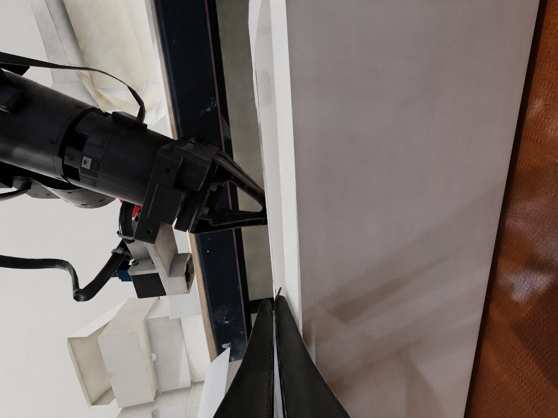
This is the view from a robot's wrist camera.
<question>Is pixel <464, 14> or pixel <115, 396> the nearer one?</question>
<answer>It's pixel <464, 14>.</answer>
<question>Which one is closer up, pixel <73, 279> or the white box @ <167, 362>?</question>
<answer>Pretty sure it's pixel <73, 279>.</answer>
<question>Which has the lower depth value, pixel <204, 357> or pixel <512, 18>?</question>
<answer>That would be pixel <512, 18>.</answer>
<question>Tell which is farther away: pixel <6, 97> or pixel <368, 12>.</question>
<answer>That's pixel <6, 97>.</answer>
